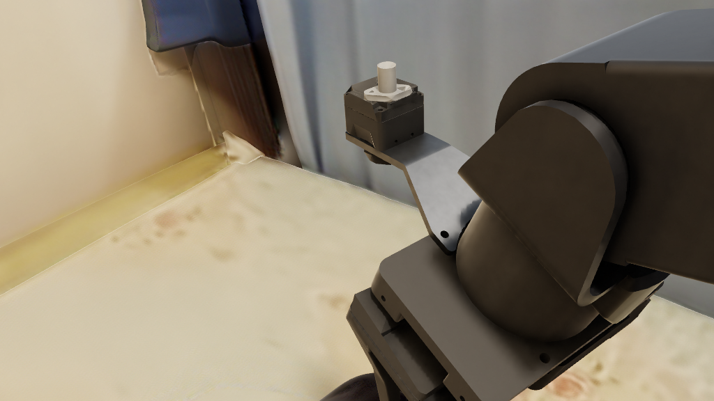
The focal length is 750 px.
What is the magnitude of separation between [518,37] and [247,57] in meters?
0.530

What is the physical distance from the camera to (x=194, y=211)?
0.858m

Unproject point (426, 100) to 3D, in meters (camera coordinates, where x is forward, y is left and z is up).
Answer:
(0.728, -0.067, 0.097)

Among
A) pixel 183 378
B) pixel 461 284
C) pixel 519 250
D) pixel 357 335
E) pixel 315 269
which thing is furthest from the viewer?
pixel 315 269

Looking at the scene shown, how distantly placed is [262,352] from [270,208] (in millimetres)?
236

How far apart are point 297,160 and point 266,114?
113 millimetres

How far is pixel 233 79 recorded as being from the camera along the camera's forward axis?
3.487 ft

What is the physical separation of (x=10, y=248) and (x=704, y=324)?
72.8cm

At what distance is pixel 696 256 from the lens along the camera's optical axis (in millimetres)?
186

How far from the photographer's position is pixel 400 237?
77.9 cm

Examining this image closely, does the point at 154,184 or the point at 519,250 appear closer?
the point at 519,250

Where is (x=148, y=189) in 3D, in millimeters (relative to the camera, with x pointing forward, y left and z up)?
(950, 265, 14)

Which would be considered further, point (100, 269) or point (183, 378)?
point (100, 269)

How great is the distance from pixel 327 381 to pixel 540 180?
17.30 inches

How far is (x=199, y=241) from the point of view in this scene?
31.67 inches

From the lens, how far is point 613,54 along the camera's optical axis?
0.192 meters

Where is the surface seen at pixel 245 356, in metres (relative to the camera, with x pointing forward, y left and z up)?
(0.646, 0.096, -0.134)

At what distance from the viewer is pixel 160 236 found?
0.819 metres

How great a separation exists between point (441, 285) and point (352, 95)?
90 mm

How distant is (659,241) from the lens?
0.632 ft

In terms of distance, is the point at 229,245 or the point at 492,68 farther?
the point at 229,245

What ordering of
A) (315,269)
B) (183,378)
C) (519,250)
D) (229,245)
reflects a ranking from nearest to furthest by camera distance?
(519,250) < (183,378) < (315,269) < (229,245)

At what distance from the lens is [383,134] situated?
30.5 cm
